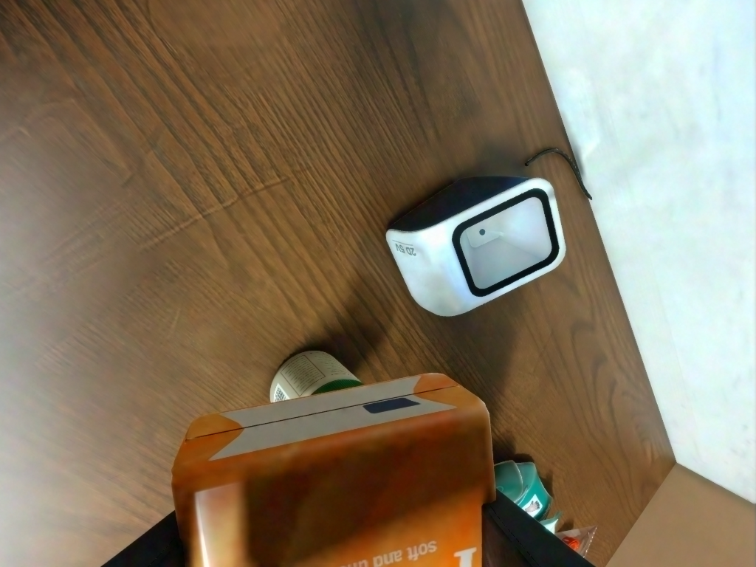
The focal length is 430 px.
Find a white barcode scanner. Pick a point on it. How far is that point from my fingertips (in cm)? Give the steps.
Where the fingertips would meet: at (349, 514), depth ~ 8.7 cm
White barcode scanner: at (497, 251), depth ~ 38.9 cm
Ahead = object depth - fingertip depth = 38.9 - 8.7 = 30.2 cm
Right of the fingertips ~ 11.3 cm
Down from the fingertips ~ -7.6 cm
Total distance = sqrt(ahead**2 + right**2 + down**2) = sqrt(30.2**2 + 11.3**2 + (-7.6)**2) = 33.1 cm
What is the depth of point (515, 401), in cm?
54.9
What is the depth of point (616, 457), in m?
0.743
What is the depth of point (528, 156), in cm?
45.1
